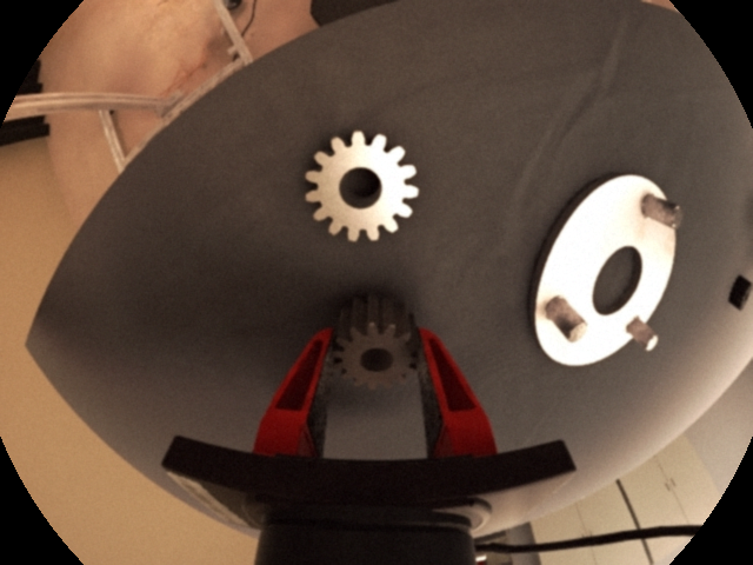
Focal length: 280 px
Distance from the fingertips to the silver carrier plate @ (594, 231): 13.1 centimeters.
